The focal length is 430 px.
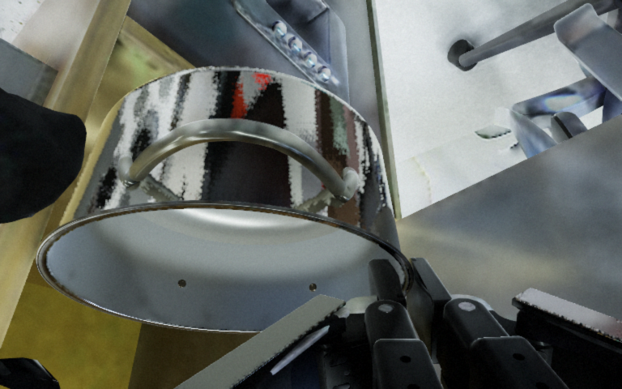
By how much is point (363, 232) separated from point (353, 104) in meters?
0.29

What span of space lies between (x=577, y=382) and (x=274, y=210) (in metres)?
0.09

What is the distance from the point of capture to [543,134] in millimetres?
663

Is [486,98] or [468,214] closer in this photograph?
[468,214]

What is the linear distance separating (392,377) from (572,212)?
200mm

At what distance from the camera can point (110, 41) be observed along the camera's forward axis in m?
0.19

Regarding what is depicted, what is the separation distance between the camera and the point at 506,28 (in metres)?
1.06

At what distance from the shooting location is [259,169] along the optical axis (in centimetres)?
11.5

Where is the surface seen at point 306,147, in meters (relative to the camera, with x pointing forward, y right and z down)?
(0.093, -0.001, -0.010)

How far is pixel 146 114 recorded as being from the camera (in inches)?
5.10

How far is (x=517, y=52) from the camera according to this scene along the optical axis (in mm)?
1125

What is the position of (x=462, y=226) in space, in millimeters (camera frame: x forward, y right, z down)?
(292, 103, 22)

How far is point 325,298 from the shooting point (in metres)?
0.12

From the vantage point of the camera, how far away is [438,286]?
0.14 meters

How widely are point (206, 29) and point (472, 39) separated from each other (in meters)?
1.01

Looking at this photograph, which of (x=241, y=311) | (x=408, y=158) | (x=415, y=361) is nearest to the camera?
(x=415, y=361)

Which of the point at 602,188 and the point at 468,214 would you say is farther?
the point at 468,214

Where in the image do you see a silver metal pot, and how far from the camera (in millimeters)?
(283,190), 113 millimeters
